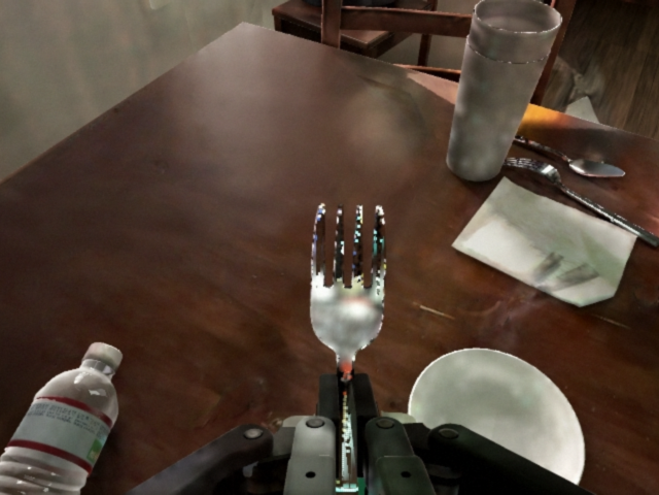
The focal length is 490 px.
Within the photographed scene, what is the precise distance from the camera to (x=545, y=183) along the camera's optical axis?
0.640m

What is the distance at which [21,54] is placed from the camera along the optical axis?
1.160 meters

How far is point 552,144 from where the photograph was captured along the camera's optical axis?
0.694 metres

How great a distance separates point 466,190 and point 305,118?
26.5cm

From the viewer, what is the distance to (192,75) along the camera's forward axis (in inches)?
31.89

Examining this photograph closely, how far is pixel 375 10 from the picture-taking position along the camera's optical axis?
872 mm

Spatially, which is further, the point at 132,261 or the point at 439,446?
the point at 132,261

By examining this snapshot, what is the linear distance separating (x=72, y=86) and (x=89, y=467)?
1227 millimetres

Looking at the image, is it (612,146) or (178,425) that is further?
(612,146)

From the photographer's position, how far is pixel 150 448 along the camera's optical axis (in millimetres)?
409

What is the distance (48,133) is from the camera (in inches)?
51.25

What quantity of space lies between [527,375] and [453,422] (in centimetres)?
7.6

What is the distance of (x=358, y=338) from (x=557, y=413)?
30.3 centimetres

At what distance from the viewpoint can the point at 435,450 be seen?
139mm

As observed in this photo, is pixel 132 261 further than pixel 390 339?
Yes

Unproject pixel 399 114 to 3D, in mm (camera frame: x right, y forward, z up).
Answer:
(105, 740, 199)

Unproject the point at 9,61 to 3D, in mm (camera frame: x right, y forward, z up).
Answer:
(-754, 1143, 438)

